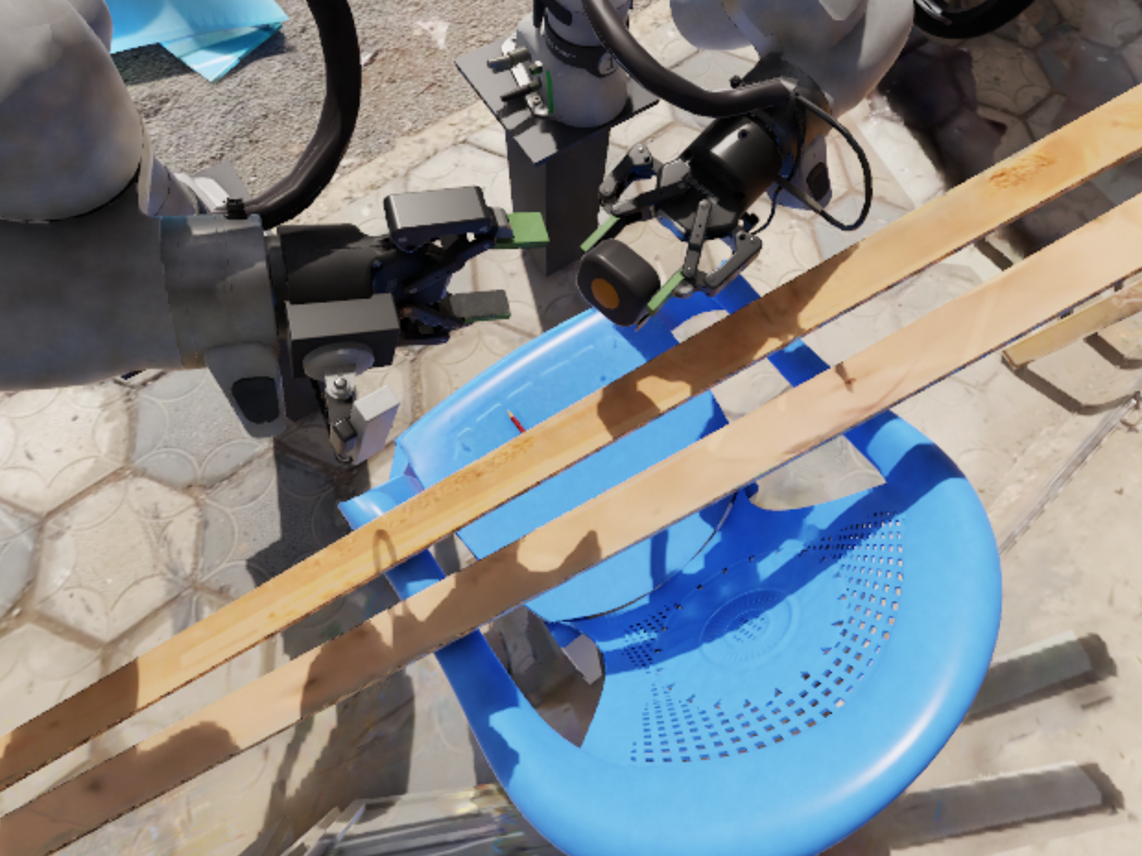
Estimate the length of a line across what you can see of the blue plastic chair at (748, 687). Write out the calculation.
True size ≈ 44.5 cm
Opposite edges: (518, 810), (999, 554)
Size in the image = √((999 − 518)² + (810 − 554)²) = 545 px
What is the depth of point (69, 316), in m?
0.301
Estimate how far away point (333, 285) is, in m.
0.364
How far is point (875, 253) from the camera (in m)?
0.599
